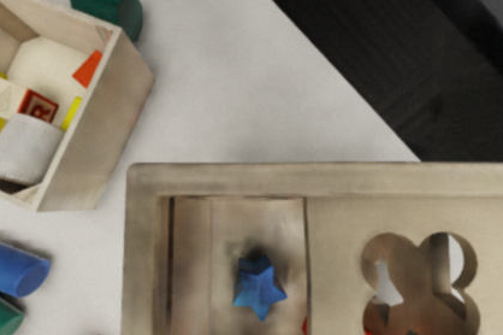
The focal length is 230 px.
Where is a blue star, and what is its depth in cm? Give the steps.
Position in the image: (256, 286)
Edges: (240, 257), (267, 314)
Span in pixels = √((267 - 240)² + (314 - 257)²) = 63 px
Physical span ≈ 4.7 cm
Depth = focal length · physical span / span in pixels = 230 · 4.7 / 63 = 17.2 cm
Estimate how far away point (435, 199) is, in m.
0.076
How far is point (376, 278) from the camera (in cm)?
17.4
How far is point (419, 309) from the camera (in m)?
0.123
